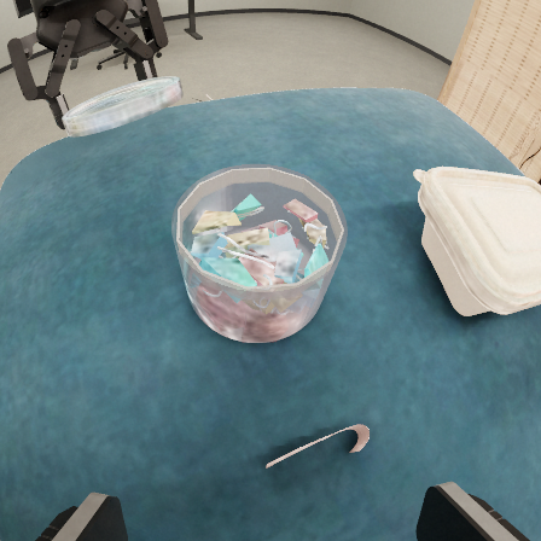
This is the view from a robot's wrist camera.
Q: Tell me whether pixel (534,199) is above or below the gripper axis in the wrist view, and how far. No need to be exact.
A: Up 6 inches.
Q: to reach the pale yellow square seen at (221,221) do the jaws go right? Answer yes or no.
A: No.
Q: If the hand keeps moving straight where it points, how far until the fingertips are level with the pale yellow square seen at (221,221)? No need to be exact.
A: 4 inches.
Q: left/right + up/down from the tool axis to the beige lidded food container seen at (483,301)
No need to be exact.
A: Right 6 inches, then up 2 inches.
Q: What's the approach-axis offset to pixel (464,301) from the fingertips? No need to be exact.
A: 5 inches.
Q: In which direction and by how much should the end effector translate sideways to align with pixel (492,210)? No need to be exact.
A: Right 7 inches.
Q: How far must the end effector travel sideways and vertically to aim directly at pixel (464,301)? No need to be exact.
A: Right 6 inches, then up 2 inches.
